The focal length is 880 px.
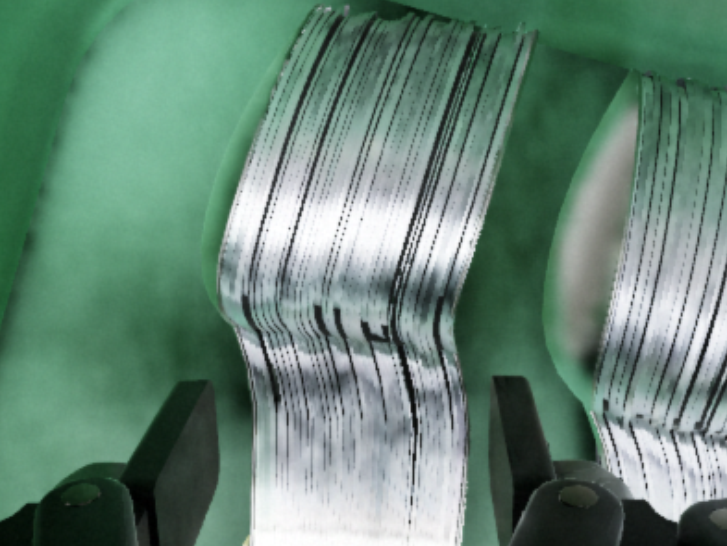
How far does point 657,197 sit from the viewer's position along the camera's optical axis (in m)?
0.141

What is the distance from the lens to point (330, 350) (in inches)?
6.46

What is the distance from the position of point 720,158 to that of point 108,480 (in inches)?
4.23

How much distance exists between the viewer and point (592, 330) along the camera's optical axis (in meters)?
0.146

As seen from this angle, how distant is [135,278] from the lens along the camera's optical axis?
7.42 inches

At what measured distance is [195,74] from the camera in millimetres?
186

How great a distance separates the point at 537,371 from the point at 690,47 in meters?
0.071

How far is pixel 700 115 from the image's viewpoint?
145 millimetres

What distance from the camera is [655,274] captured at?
0.142 metres

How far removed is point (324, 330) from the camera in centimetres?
15.9

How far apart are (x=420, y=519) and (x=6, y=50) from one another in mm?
114

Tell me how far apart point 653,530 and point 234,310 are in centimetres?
7.8

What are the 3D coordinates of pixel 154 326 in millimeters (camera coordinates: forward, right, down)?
(189, -44, 11)

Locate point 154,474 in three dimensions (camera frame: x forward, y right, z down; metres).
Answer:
(0.129, -0.030, 0.029)

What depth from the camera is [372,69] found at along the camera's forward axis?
0.146 meters

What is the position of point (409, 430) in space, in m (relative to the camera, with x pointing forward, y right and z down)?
(0.166, 0.009, 0.030)
